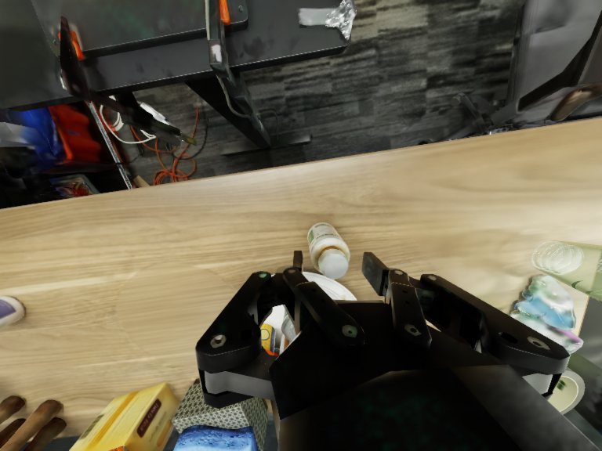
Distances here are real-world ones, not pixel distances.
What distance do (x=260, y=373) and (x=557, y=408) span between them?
527 millimetres

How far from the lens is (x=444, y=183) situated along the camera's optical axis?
9.40 inches

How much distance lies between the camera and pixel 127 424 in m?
0.267

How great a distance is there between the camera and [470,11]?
3.422ft

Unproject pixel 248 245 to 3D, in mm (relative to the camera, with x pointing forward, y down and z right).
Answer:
(258, 30, -77)

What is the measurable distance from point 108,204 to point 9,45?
311mm

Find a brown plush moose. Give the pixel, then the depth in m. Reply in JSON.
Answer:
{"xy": [12, 441], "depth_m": 0.281}

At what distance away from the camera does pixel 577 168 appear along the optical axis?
235 millimetres

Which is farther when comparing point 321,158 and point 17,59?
point 321,158

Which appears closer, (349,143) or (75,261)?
(75,261)

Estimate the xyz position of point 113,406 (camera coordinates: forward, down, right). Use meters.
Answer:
(0.307, 0.319, -0.330)

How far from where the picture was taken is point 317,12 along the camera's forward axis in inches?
10.56

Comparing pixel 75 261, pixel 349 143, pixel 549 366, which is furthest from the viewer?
pixel 349 143

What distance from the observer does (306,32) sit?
27.5 centimetres

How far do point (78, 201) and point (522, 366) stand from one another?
1.434ft

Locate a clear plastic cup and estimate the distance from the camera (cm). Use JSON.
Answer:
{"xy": [553, 254], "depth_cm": 24.1}

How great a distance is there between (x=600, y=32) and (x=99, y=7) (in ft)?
3.827

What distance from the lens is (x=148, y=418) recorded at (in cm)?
27.7

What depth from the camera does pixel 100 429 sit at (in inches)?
10.82
